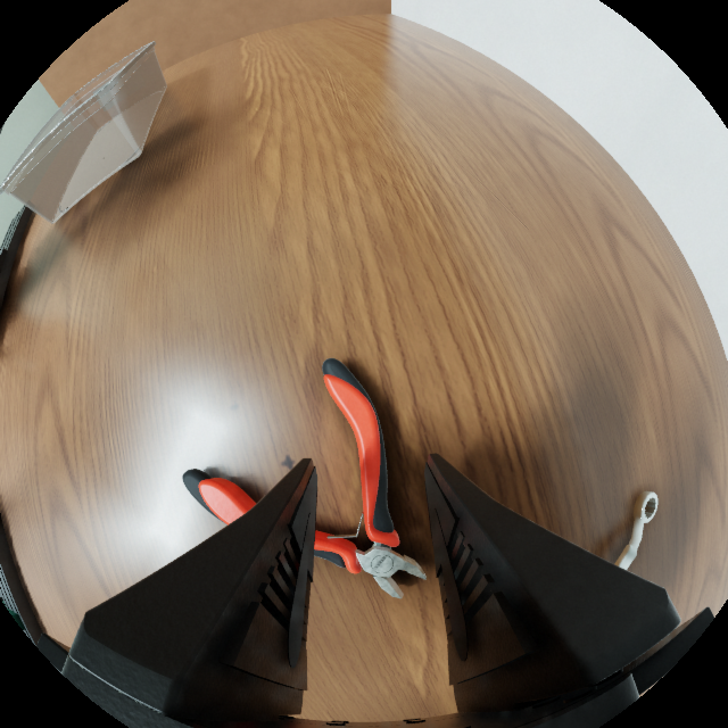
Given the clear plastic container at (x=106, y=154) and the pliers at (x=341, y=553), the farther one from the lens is the clear plastic container.
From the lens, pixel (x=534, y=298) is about 14 centimetres away.
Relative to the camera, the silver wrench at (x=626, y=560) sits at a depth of 9 centimetres.
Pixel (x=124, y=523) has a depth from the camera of 12 centimetres.
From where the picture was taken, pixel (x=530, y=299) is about 14 centimetres away.
